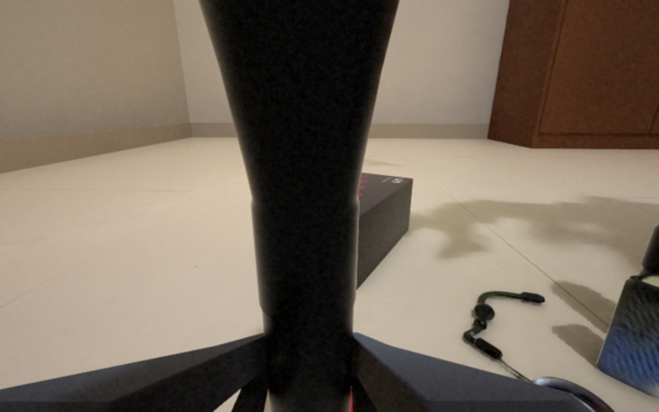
The distance from the camera to the surface at x=15, y=151 is 0.97 metres.
A straight line from the surface at x=113, y=32 to the surface at x=583, y=113 would be 2.29 metres long.
Of the surface at x=365, y=368 and the surface at x=583, y=113, the one sitting further away is the surface at x=583, y=113.
Comparing the surface at x=652, y=372 with the surface at x=604, y=94, the nearer to the camera is the surface at x=652, y=372.
The z-distance from the camera to the surface at x=113, y=32 is 1.39 metres.
From the lens, the surface at x=142, y=102 is about 1.59 metres away.
The Euclidean distance from the surface at x=142, y=102 to the surface at x=365, y=368 measures 1.92 metres.
